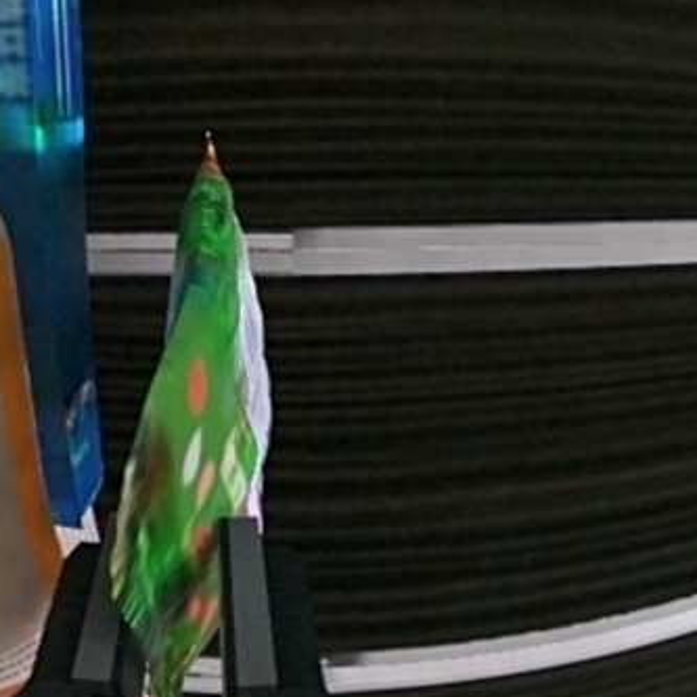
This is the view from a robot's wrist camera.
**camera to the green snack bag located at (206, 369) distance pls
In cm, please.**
It's 9.0 cm away.

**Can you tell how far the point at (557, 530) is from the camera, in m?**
It's roughly 0.753 m from the lens.

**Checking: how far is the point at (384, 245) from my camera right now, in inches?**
The camera is 26.7 in from the point at (384, 245).

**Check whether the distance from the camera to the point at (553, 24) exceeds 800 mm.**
no

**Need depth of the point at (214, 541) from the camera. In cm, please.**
I'd say 10.5 cm.

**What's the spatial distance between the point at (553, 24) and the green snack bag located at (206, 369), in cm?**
Approximately 54.6 cm.

